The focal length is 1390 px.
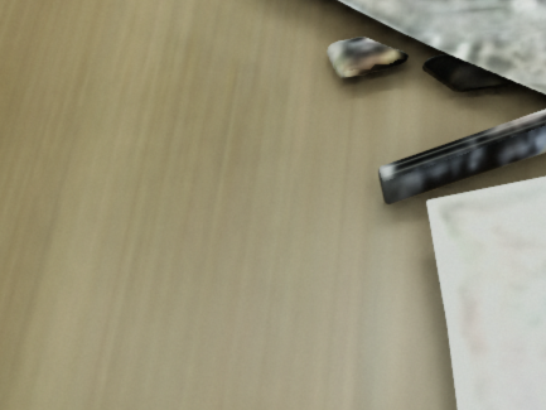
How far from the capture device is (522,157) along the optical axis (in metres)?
0.380

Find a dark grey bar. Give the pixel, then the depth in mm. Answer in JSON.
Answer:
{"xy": [492, 146], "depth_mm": 376}

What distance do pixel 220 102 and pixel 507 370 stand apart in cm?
14.0

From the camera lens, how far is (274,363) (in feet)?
1.155

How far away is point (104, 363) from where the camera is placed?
0.362m

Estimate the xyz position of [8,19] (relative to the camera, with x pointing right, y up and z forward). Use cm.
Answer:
(-9.0, 6.3, 47.2)

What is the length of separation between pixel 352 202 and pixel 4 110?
0.124m

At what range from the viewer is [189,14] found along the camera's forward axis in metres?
0.456

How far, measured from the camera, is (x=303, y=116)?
413 millimetres

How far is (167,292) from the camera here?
37.5 centimetres

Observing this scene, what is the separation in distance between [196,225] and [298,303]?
0.143 ft

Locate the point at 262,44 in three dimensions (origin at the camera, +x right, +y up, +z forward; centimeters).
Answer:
(-0.3, 5.0, 43.8)

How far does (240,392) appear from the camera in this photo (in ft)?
1.141

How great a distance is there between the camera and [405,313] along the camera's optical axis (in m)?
0.355
